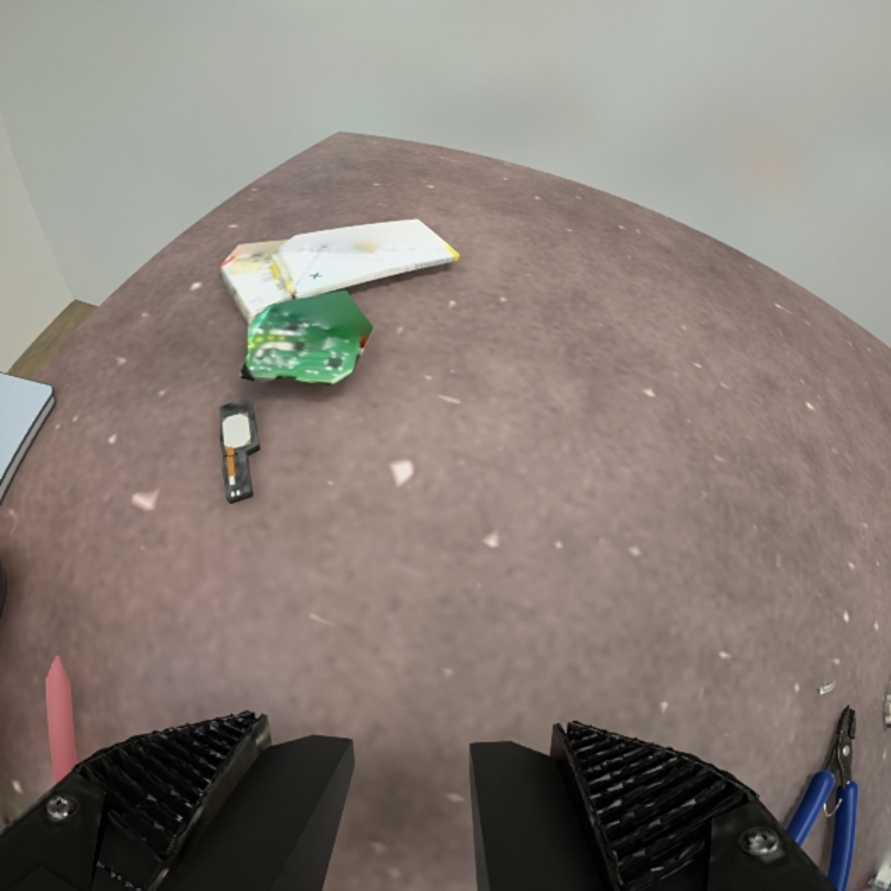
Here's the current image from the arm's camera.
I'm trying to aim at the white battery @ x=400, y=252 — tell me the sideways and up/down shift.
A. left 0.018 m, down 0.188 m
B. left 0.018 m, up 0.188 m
B. left 0.018 m, up 0.188 m
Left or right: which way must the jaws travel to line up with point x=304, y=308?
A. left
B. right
A. left
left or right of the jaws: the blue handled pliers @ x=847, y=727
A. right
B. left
A. right
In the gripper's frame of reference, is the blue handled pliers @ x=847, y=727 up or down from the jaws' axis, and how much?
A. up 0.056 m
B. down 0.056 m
B. down 0.056 m
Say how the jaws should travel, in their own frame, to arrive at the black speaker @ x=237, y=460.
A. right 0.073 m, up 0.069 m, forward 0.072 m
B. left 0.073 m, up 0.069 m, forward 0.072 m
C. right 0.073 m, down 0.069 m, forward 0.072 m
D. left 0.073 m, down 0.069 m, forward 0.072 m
B. left 0.073 m, up 0.069 m, forward 0.072 m
